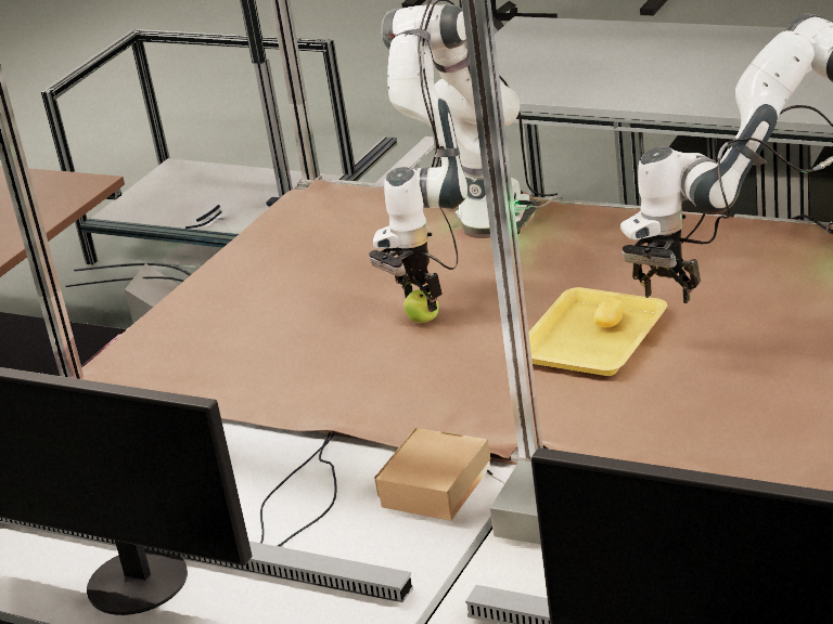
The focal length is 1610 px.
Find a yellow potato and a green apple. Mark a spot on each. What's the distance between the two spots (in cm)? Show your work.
Yellow potato: at (610, 319), depth ~ 373.9 cm
Green apple: at (415, 302), depth ~ 388.5 cm
Offset across the image ~ 45.3 cm
Depth offset = 388.5 - 373.9 = 14.6 cm
Straight-line distance = sqrt(offset across the image**2 + depth offset**2) = sqrt(45.3**2 + 14.6**2) = 47.6 cm
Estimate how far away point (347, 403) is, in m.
3.64
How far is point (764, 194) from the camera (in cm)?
499.7
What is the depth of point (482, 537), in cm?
319.2
